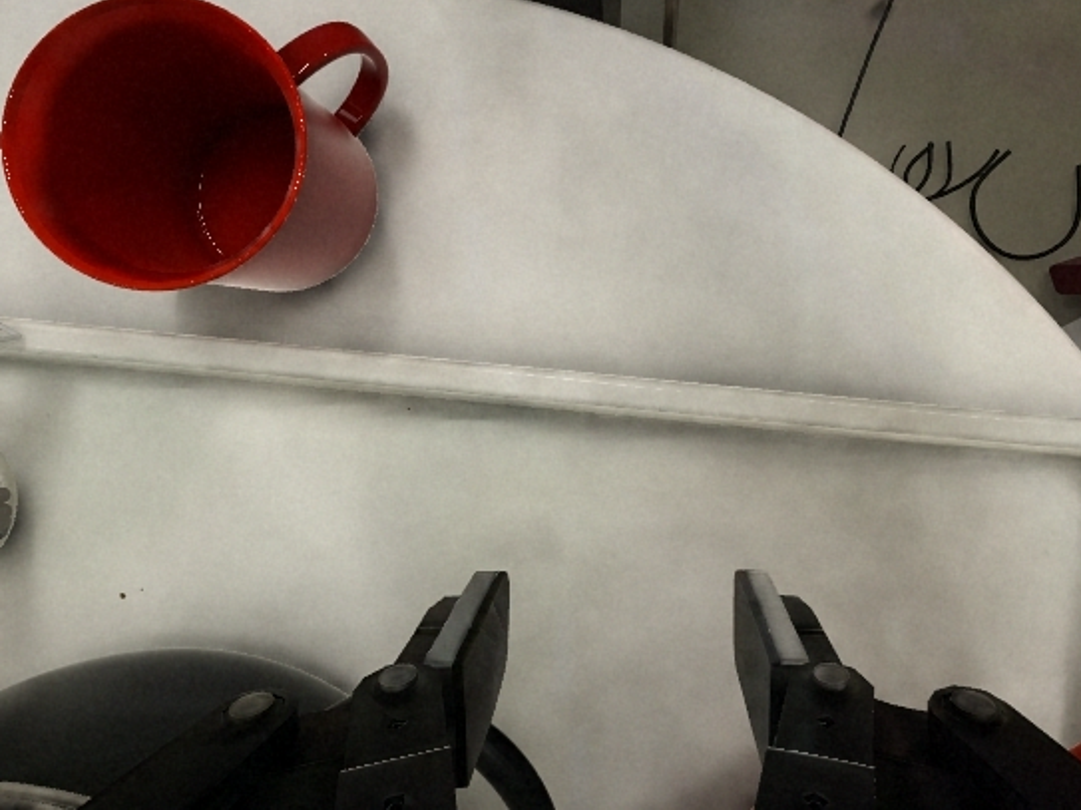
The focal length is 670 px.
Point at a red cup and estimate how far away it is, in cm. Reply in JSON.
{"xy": [221, 156], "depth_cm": 28.4}
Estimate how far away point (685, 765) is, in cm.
28.3
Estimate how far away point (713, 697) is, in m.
0.284
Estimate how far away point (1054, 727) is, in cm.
28.7
